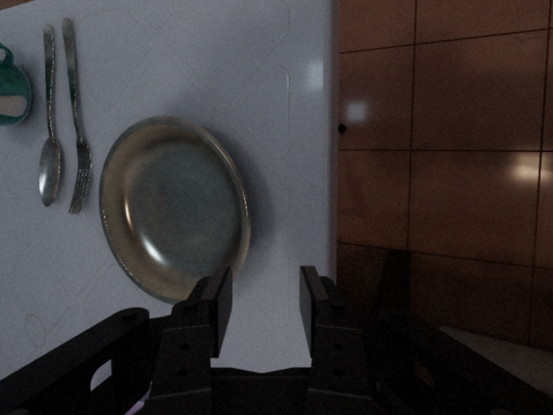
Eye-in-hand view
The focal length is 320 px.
estimated depth of the green mug at (0, 96) - 32.5 cm
camera depth of the silver metal plate at (194, 215) - 29.9 cm
sensor-to-silver fork at (82, 178) distance - 34.8 cm
farther target (the spot at pixel (65, 276), the spot at pixel (430, 294)) - the spot at pixel (430, 294)
depth at the spot at pixel (192, 269) - 31.2 cm
nearest pick (the spot at pixel (493, 273), the silver spoon at (53, 165)) - the silver spoon at (53, 165)
